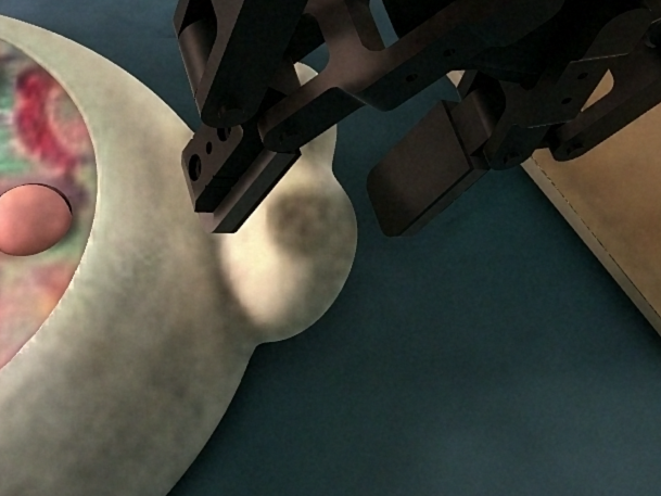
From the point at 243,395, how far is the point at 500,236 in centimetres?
9.6

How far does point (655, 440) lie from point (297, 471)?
101mm

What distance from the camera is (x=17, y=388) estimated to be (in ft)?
0.765

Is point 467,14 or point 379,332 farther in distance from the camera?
point 379,332

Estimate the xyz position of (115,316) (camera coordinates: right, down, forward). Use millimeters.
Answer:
(-53, 17, 246)

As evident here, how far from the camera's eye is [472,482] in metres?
0.273

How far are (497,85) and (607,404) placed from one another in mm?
99

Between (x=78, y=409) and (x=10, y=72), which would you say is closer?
(x=78, y=409)

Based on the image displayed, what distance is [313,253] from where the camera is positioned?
9.88 inches

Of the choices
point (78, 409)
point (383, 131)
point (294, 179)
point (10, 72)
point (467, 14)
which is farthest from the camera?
point (383, 131)

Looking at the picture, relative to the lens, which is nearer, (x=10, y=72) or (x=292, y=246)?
(x=292, y=246)

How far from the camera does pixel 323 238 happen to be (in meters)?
0.252

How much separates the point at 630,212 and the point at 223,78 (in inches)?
6.48

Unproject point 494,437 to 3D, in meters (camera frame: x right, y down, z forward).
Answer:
(0.046, 0.054, 0.279)

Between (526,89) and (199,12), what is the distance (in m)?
0.078

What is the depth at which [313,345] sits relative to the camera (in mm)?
295

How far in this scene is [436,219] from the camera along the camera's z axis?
31.8 cm

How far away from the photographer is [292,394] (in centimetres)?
28.7

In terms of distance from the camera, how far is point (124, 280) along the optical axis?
250 millimetres

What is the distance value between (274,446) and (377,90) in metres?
0.122

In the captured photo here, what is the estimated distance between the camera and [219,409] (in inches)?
10.84

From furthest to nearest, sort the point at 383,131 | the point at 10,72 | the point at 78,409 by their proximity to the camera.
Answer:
the point at 383,131
the point at 10,72
the point at 78,409

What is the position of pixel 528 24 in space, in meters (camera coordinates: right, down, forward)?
(0.037, -0.042, 0.188)
